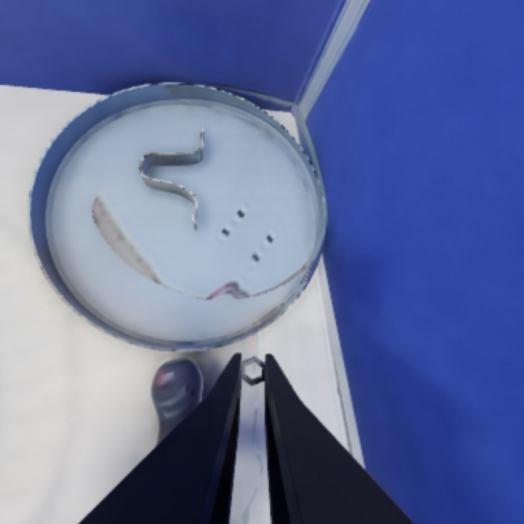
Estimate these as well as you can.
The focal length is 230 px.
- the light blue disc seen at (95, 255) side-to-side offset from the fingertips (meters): left: 0.107
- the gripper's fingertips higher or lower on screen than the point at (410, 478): higher
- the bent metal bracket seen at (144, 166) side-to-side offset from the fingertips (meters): left: 0.079
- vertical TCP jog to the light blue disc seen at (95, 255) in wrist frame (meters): up: 0.025
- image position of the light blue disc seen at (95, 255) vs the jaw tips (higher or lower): higher
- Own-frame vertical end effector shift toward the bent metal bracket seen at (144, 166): up
